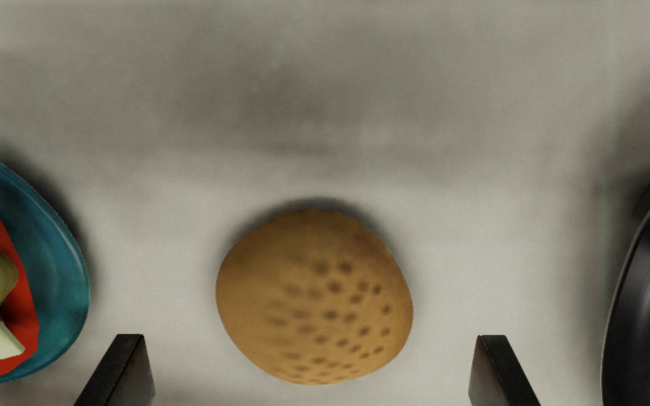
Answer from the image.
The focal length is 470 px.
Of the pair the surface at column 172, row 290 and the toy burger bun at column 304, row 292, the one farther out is the surface at column 172, row 290.
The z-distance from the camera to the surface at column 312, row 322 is 0.146 m.
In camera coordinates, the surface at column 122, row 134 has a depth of 0.146 m.
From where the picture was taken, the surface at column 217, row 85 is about 0.139 m away.
